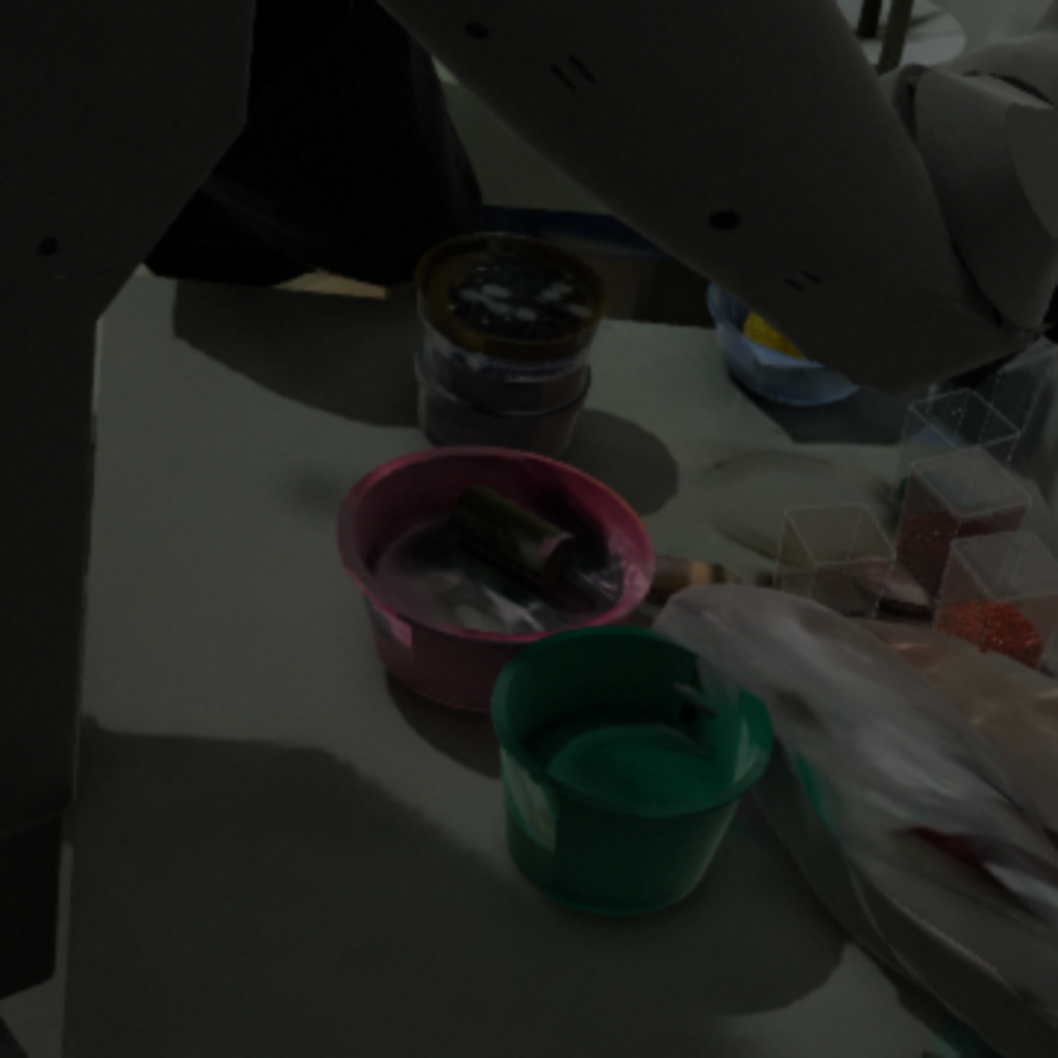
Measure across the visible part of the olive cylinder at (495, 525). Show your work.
True size ≈ 6.5 cm
Edges: (456, 502), (570, 569)
Size in the image = √((570 - 456)² + (569 - 502)²) = 132 px
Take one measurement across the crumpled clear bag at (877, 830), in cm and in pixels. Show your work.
True size ≈ 11.3 cm
Edges: (807, 878), (995, 751)
Size in the image = √((995 - 807)² + (878 - 751)²) = 227 px
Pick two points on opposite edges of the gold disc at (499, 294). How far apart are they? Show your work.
True size ≈ 10.5 cm
Edges: (415, 281), (604, 312)
Size in the image = √((604 - 415)² + (312 - 281)²) = 192 px
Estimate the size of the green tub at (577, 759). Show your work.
True size ≈ 13.6 cm
Edges: (631, 626), (631, 913)
Size in the image = 913 - 626 = 287 px
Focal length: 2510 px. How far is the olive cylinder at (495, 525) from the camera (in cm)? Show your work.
Distance = focal length · true size / size in the image = 2510 · 6.5 / 132 = 123.6 cm
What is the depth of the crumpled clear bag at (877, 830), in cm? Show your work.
Distance = focal length · true size / size in the image = 2510 · 11.3 / 227 = 124.9 cm
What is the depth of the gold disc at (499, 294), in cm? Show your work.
Distance = focal length · true size / size in the image = 2510 · 10.5 / 192 = 137.3 cm
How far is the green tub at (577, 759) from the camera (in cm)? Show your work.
Distance = focal length · true size / size in the image = 2510 · 13.6 / 287 = 118.9 cm
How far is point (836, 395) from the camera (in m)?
1.505
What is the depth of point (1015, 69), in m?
1.074
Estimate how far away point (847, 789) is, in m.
1.147
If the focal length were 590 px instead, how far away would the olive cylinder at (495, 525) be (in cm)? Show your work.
Distance = focal length · true size / size in the image = 590 · 6.5 / 132 = 29.1 cm
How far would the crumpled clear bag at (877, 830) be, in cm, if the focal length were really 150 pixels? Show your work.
Distance = focal length · true size / size in the image = 150 · 11.3 / 227 = 7.5 cm
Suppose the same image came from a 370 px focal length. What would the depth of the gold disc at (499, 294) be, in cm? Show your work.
Distance = focal length · true size / size in the image = 370 · 10.5 / 192 = 20.2 cm
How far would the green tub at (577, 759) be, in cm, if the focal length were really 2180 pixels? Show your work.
Distance = focal length · true size / size in the image = 2180 · 13.6 / 287 = 103.3 cm
